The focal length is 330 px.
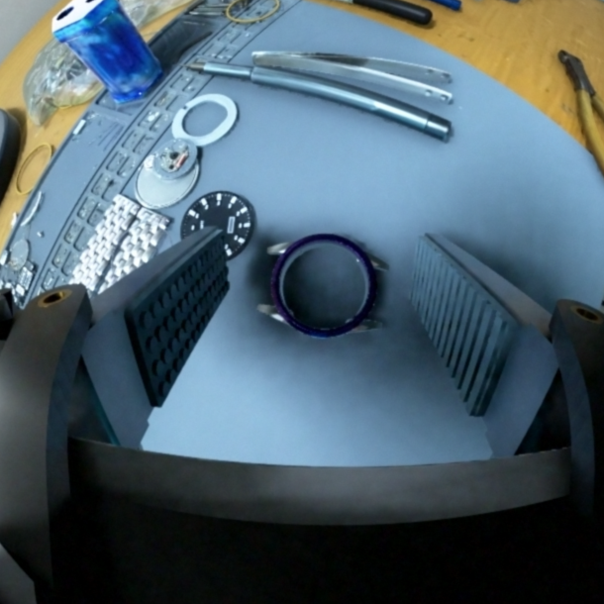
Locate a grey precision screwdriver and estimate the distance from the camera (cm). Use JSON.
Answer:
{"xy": [377, 108], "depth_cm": 12.9}

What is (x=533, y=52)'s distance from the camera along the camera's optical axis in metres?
0.144

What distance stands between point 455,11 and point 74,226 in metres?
0.267

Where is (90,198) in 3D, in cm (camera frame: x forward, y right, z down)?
(14.2, -10.7, -5.5)

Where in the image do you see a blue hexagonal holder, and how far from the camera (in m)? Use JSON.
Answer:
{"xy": [98, 31], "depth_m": 0.094}

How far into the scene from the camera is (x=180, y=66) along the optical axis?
14.6 centimetres

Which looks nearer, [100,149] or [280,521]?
[280,521]

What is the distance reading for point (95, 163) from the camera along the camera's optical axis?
14.5 cm

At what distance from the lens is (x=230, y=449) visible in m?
0.125

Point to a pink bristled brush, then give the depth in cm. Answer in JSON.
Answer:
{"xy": [399, 10], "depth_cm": 13.8}

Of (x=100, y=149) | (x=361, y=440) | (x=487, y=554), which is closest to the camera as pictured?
(x=487, y=554)

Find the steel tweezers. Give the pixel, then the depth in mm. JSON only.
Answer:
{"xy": [339, 67], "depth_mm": 135}

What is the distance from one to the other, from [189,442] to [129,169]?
5.15 inches

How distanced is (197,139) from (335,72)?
2.92 inches

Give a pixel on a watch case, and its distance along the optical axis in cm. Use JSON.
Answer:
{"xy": [369, 262], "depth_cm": 12.0}

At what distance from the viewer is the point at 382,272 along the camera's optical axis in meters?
0.130

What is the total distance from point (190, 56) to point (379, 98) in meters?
0.109

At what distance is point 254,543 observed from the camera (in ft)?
0.056

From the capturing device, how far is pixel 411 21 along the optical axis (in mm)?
143

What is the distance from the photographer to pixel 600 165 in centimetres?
12.6

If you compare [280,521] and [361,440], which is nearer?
[280,521]

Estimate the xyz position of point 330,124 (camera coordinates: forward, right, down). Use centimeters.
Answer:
(13.9, 1.2, -8.2)
